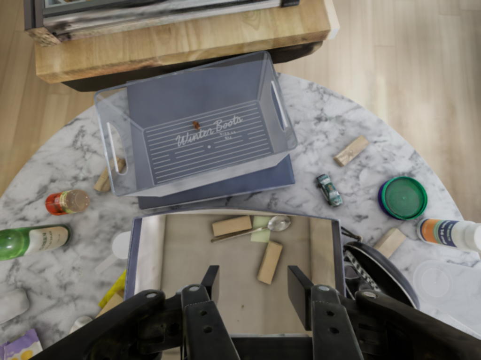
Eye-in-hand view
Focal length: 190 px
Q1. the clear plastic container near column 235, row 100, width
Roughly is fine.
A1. About 17 centimeters

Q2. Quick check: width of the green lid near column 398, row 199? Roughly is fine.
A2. About 9 centimeters

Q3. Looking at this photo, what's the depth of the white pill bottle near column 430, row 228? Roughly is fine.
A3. About 36 centimeters

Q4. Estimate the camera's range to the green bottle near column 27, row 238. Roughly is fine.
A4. About 31 centimeters

